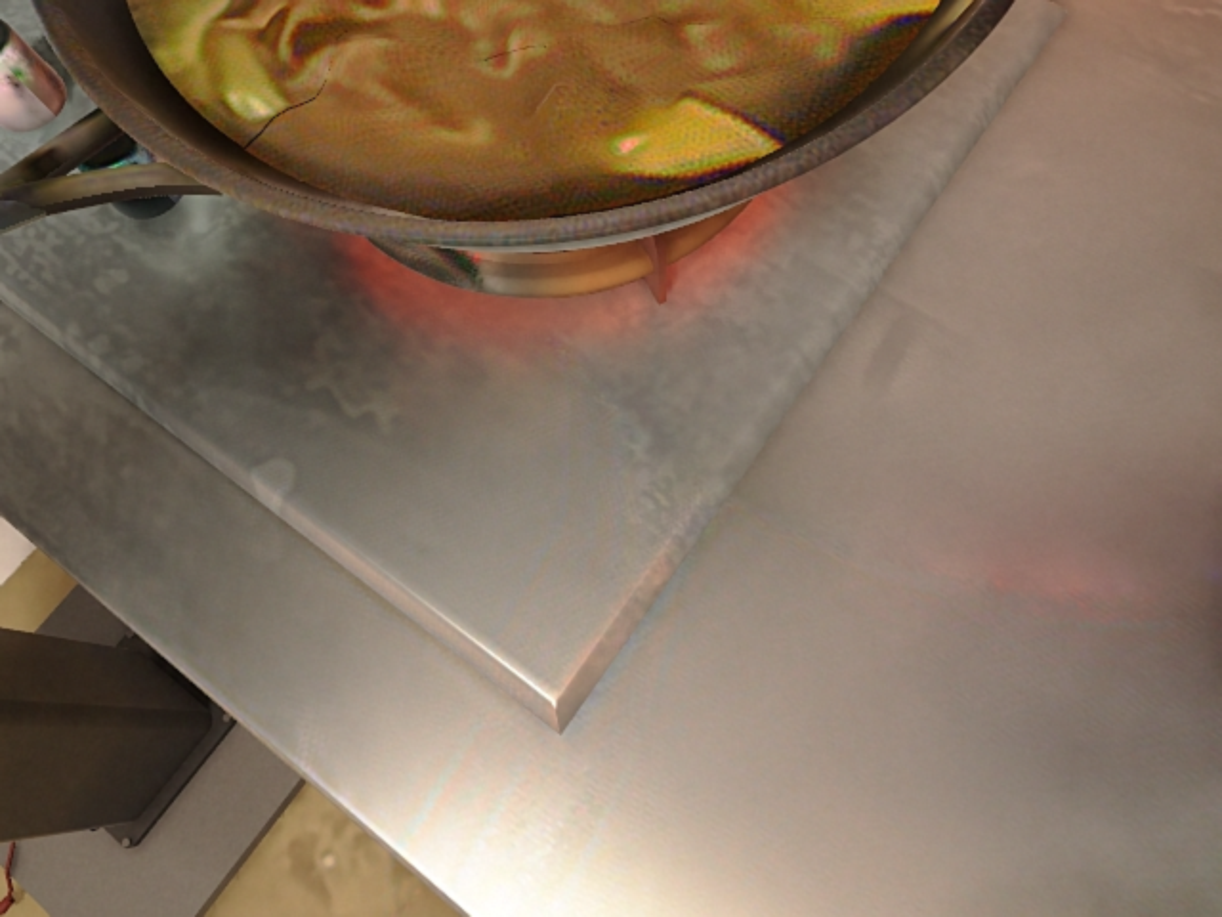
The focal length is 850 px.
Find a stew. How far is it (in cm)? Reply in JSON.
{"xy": [625, 107], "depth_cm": 26.2}
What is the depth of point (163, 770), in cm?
102.8
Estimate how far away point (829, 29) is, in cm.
26.3
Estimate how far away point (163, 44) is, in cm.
27.7
